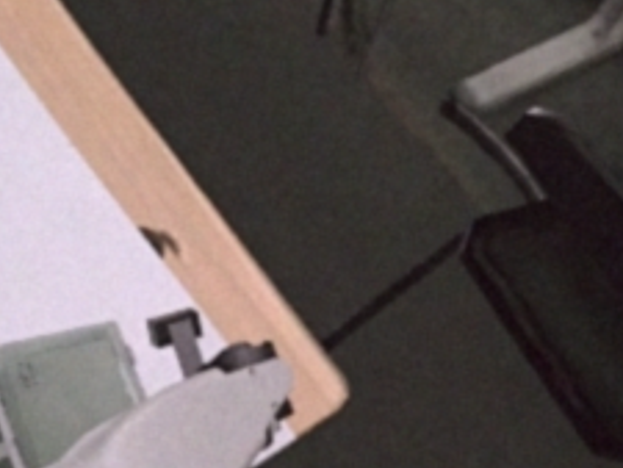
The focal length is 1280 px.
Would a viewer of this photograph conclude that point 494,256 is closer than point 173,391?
No

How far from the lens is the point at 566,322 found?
170.9 cm

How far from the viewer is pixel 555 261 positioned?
68.95 inches

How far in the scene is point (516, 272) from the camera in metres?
1.727

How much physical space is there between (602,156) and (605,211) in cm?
6.6

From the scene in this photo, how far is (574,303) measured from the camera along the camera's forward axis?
1727mm

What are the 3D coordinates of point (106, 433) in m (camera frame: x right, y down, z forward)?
(-0.139, 0.136, 0.878)

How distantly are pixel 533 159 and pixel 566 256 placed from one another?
1.010ft

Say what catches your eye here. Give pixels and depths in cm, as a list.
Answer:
- black chair (621, 339): 171.6 cm

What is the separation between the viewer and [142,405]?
893 mm

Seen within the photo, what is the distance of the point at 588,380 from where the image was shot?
5.490 ft

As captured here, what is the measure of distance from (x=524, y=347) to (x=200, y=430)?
0.859 metres

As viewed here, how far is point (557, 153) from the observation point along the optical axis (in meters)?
1.450

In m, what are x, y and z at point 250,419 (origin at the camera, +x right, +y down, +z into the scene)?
(-0.044, 0.136, 0.939)

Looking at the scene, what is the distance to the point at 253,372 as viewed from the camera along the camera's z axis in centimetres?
96.0

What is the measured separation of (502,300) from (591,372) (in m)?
0.152
